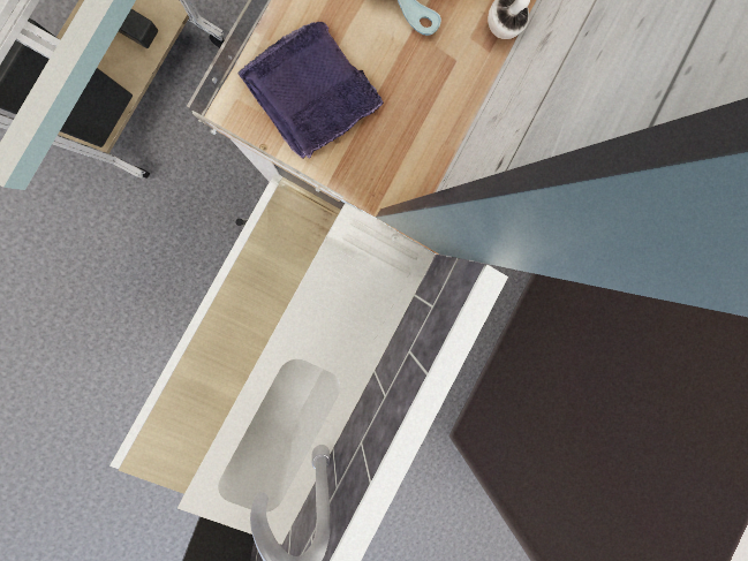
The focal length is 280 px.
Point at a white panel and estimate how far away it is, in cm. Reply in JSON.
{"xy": [231, 260], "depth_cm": 40.1}
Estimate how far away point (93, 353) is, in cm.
81.5
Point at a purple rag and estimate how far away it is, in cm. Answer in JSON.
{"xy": [288, 84], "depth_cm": 28.4}
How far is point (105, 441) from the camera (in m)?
0.83
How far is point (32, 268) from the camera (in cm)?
78.4
